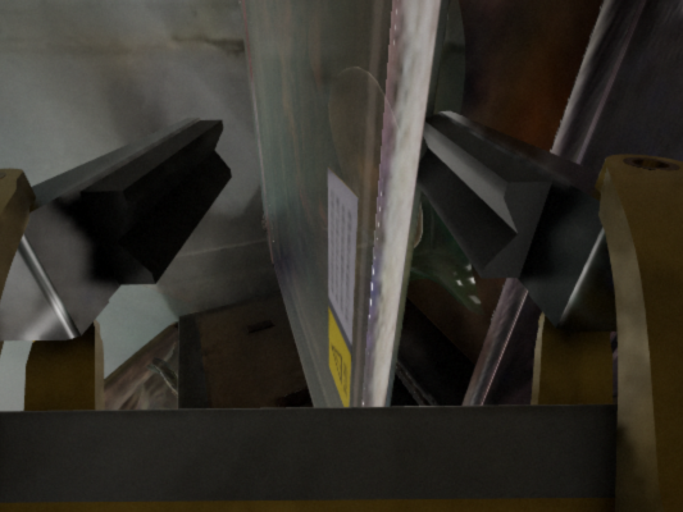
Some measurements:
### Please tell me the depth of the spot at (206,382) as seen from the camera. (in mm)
517

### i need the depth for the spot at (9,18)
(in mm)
421

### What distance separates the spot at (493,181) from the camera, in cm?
6.4

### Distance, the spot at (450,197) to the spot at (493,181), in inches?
1.1

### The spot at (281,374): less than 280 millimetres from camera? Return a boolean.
False

